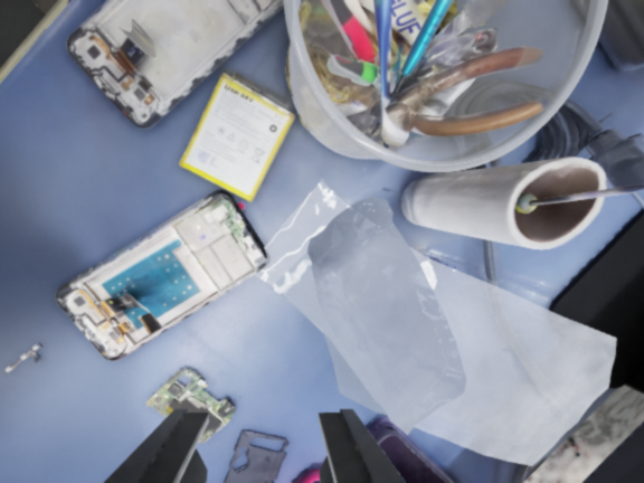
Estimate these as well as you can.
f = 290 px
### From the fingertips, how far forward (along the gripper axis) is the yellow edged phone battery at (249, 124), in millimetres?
94 millimetres

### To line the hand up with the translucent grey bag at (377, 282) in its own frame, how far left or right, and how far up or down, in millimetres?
right: 78 millimetres, up: 52 millimetres

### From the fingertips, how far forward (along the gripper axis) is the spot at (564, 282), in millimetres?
176 millimetres

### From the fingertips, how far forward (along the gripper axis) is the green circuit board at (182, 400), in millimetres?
152 millimetres

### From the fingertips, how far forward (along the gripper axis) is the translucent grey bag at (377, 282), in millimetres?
111 millimetres

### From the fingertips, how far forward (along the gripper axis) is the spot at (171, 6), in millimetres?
68 millimetres

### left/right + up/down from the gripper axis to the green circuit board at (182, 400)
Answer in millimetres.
left: 77 millimetres, down: 49 millimetres

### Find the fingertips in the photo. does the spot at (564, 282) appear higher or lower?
higher

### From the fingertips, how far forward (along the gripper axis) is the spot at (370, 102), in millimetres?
83 millimetres

